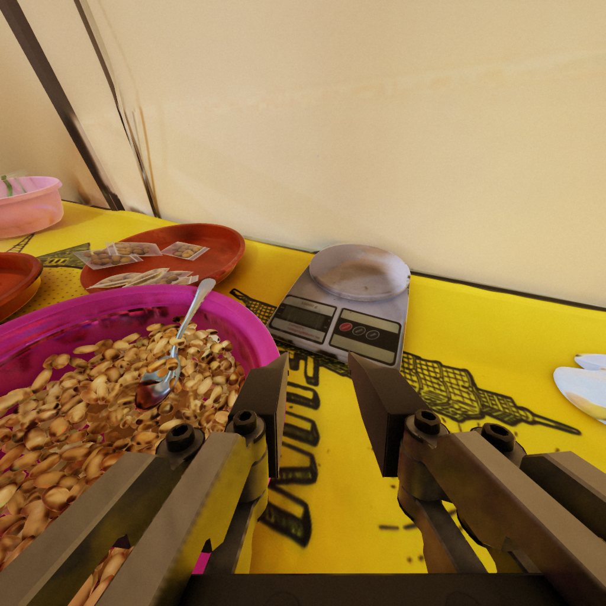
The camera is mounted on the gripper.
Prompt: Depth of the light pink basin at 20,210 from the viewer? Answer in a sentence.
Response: The camera is 472 mm from the light pink basin at 20,210.

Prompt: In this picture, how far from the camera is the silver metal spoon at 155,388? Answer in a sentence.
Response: The camera is 179 mm from the silver metal spoon at 155,388.

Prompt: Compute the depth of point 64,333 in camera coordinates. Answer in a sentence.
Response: I'd estimate 204 mm.

